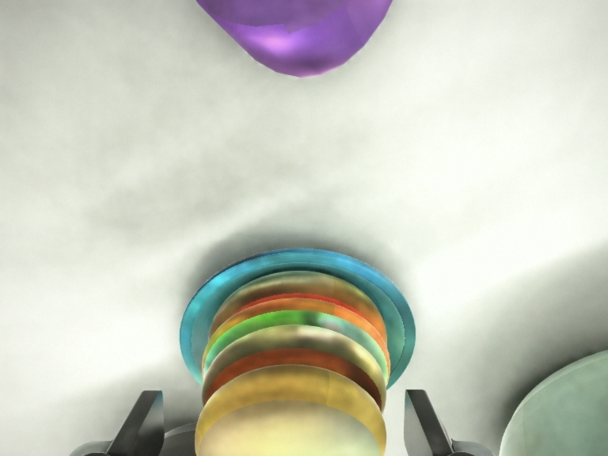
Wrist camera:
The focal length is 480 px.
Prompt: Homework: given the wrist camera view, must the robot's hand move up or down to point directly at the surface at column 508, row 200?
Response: Up, in the image.

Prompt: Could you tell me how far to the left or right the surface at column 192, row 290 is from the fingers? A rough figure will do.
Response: 4 cm left.

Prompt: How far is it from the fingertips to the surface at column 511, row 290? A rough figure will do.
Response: The fingertips are 10 cm from the surface at column 511, row 290.

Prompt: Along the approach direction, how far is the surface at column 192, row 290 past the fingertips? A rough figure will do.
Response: Something like 3 cm.

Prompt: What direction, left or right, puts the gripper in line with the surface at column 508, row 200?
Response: It's right for the surface at column 508, row 200.

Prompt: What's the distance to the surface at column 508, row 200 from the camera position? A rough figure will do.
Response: That's 18 cm.

